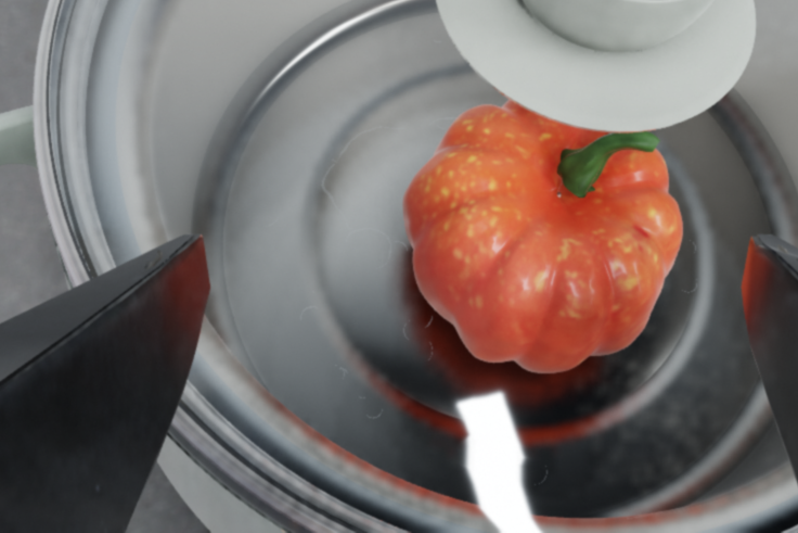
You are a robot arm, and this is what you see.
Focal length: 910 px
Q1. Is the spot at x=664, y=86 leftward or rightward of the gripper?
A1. Right

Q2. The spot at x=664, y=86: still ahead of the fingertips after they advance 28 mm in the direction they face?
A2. Yep

